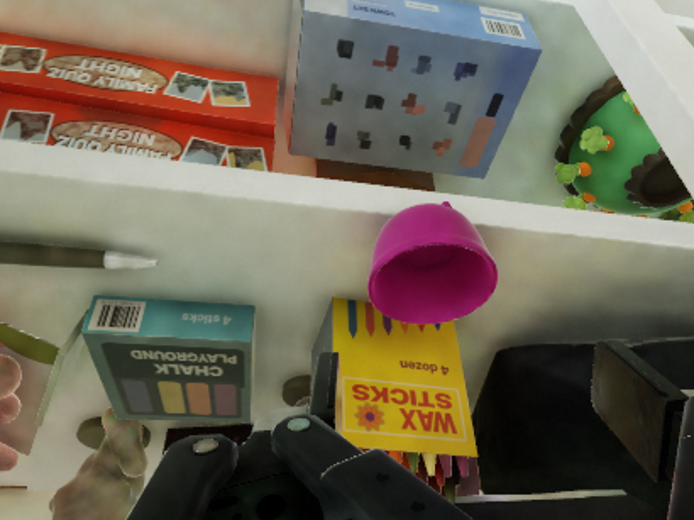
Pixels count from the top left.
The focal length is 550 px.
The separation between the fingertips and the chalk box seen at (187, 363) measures 18.8 cm.
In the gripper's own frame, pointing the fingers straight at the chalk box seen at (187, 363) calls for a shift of 12.6 cm left and 5.6 cm down.
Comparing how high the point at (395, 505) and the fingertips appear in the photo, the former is lower.
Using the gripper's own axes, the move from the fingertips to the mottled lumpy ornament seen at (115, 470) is 20.1 cm left, 16.2 cm down and 18.2 cm forward.
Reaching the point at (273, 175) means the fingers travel 7.1 cm left, 4.8 cm up and 10.9 cm forward.
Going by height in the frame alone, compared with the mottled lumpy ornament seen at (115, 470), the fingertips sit higher.
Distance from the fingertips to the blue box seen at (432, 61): 33.8 cm.
